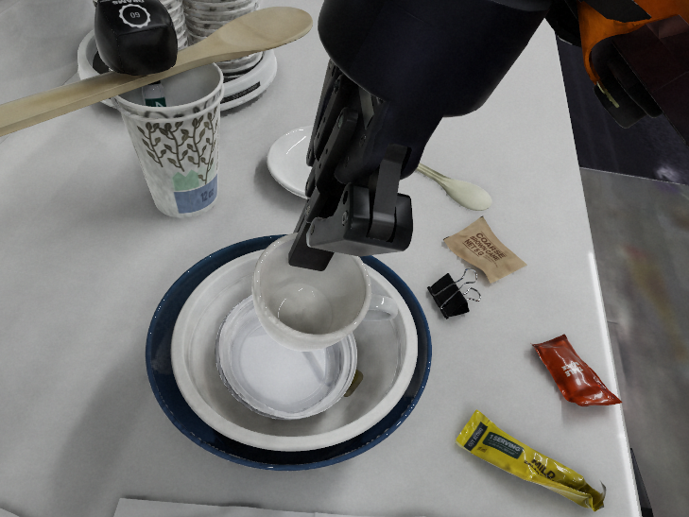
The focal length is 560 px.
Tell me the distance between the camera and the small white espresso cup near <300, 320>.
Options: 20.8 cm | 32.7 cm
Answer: 32.7 cm
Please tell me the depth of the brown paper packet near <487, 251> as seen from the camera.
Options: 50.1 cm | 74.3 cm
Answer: 50.1 cm
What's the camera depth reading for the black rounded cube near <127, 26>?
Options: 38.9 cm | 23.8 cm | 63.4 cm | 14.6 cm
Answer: 38.9 cm
